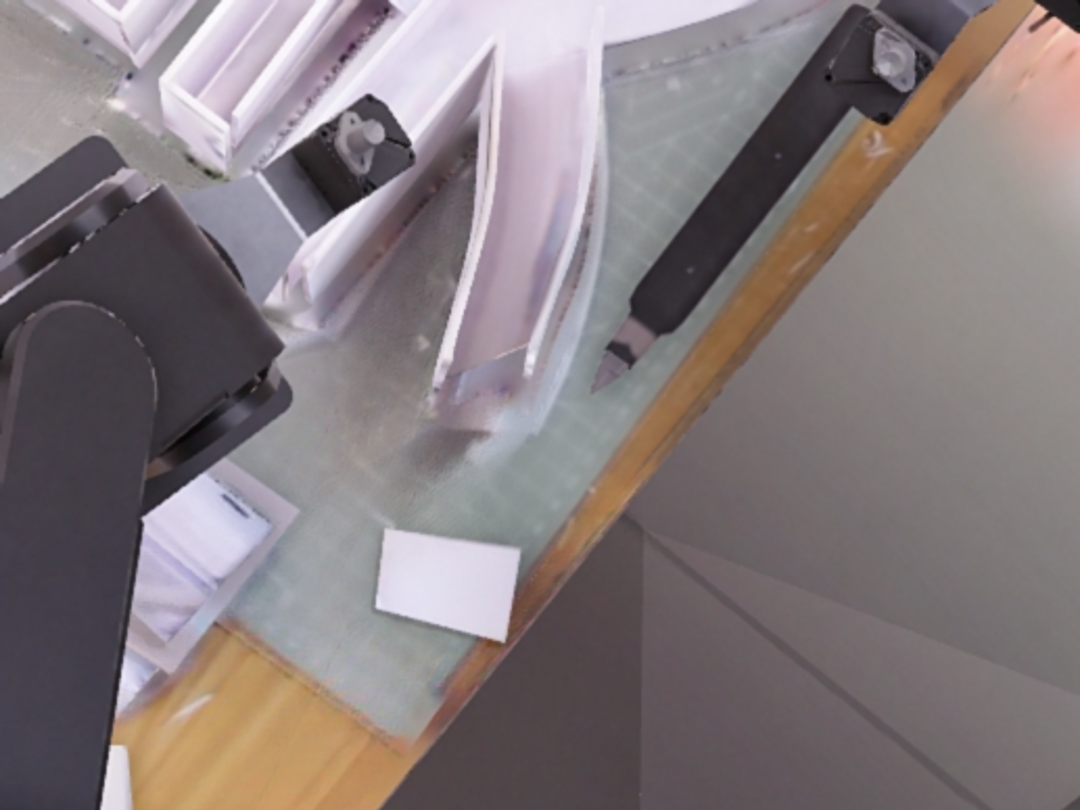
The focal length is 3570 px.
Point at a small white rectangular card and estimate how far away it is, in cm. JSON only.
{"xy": [473, 581], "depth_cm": 125.4}
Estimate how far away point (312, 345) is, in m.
1.265
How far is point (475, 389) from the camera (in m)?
1.267
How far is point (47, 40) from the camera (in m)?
1.272
